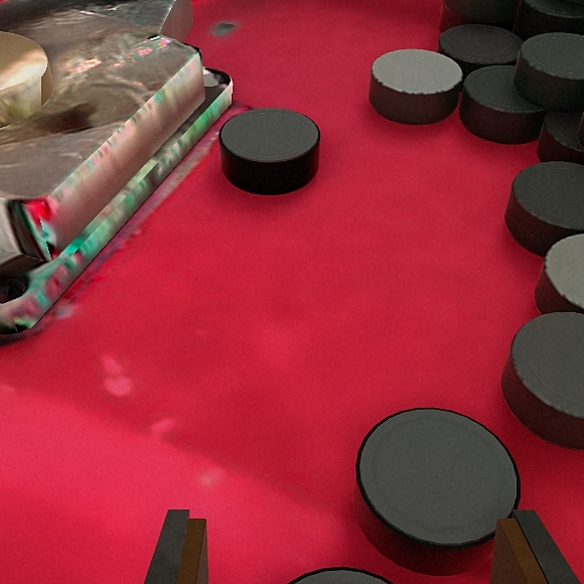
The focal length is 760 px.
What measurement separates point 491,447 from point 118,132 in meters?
0.142

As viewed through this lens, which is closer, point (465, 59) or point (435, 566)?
point (435, 566)

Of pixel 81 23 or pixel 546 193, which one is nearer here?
pixel 546 193

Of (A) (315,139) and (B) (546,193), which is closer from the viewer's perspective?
(B) (546,193)

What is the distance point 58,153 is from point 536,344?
0.142m

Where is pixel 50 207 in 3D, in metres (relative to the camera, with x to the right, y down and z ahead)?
(-0.066, -0.023, 0.207)

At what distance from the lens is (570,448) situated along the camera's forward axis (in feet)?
0.600

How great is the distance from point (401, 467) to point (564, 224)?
0.101 metres

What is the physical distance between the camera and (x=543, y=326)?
0.636ft

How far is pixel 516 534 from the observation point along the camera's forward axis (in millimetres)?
125

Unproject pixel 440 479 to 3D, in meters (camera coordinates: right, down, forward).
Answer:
(0.031, 0.040, 0.160)

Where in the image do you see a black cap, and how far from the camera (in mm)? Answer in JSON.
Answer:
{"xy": [282, 147], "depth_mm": 251}

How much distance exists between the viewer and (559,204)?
23.0 centimetres

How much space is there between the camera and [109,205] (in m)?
0.235

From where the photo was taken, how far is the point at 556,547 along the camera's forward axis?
0.398ft

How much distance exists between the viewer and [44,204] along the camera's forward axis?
204 mm

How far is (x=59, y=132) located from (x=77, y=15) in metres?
0.081

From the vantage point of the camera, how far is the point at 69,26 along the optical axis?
27.8 cm
